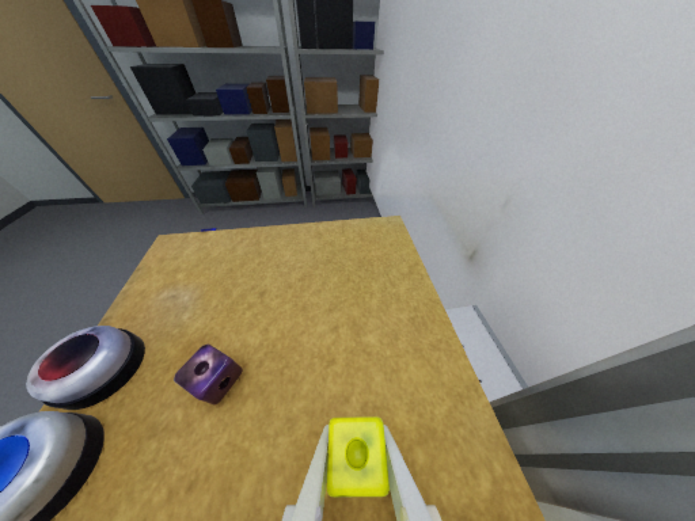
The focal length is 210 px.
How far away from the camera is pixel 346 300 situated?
0.892 feet

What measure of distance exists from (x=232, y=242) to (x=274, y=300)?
0.472 ft

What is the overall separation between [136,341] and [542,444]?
0.397 metres

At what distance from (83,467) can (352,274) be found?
0.930 feet

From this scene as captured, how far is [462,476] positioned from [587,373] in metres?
0.120

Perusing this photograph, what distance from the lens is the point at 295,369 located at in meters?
0.216

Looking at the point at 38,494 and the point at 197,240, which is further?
the point at 197,240

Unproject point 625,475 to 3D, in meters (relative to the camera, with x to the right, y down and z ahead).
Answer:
(0.172, 0.133, 0.131)

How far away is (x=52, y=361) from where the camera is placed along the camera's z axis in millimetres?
182

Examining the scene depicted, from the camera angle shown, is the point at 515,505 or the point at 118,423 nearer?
the point at 515,505

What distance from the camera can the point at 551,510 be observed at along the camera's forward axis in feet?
0.671

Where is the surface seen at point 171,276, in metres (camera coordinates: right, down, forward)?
(-0.246, 0.022, 0.296)

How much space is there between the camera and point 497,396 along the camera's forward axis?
570 mm

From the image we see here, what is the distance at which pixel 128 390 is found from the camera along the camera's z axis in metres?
0.203

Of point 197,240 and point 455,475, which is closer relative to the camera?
point 455,475

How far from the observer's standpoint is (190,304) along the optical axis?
0.872 ft

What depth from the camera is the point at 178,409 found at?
0.193 meters

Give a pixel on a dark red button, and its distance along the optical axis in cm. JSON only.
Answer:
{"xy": [78, 353], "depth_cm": 18.7}

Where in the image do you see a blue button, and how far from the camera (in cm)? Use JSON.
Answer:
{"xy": [56, 445], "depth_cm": 14.9}

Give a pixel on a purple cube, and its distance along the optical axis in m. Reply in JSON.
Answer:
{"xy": [198, 375], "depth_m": 0.186}
